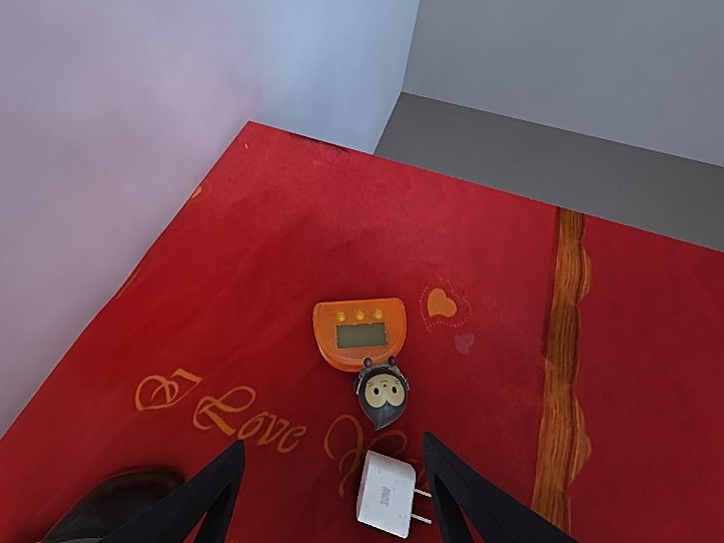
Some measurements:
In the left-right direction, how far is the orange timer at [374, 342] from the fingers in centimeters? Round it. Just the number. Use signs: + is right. 3
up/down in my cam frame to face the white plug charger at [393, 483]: down
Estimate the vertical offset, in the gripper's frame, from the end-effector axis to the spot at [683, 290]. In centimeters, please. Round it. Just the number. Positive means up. 4
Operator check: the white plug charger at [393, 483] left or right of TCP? right
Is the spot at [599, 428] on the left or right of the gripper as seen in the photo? right
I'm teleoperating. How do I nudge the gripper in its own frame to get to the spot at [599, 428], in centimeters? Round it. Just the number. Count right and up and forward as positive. [19, -5, 7]
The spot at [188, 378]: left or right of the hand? left
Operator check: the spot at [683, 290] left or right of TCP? right
